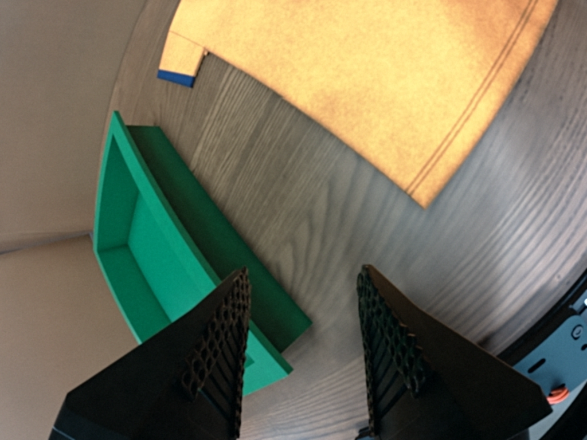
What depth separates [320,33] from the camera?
175 millimetres

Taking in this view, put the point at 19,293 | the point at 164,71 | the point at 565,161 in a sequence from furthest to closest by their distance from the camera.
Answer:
the point at 19,293 > the point at 164,71 > the point at 565,161

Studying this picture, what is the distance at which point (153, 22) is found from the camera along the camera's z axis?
31.6cm

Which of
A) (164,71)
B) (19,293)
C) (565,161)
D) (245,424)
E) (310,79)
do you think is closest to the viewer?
(565,161)

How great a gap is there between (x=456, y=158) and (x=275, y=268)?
0.606ft

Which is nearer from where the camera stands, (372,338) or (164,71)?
(372,338)

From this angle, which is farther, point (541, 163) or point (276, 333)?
point (276, 333)

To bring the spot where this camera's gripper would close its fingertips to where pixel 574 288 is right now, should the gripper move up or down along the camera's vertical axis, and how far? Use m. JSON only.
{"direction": "down", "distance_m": 0.024}

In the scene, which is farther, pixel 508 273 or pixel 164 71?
pixel 164 71

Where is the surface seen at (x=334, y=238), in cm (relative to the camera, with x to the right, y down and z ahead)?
(3.3, 1.5, 20.9)

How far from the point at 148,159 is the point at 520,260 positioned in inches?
14.35

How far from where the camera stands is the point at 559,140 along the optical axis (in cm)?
10.1

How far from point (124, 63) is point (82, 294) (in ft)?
1.931

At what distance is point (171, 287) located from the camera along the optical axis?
0.367 metres

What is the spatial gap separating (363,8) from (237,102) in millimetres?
151

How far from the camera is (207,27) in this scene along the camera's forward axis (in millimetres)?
241

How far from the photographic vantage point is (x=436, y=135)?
5.84 inches

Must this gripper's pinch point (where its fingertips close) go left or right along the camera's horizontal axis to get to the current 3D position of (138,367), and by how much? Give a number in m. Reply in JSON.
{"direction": "left", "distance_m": 0.034}

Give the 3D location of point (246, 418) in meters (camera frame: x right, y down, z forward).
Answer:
(-0.080, 0.340, 0.347)

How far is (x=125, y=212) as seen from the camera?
384 millimetres

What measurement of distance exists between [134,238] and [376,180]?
1.410 ft

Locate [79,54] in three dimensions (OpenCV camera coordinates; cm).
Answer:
(-41.8, -32.4, 30.8)

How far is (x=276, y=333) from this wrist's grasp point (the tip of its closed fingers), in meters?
0.126

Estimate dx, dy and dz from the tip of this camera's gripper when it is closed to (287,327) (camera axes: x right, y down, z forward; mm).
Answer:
(-9, 70, 114)

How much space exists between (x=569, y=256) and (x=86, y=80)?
2.437 feet

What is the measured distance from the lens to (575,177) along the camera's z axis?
9.8cm

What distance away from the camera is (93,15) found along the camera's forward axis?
0.271 metres
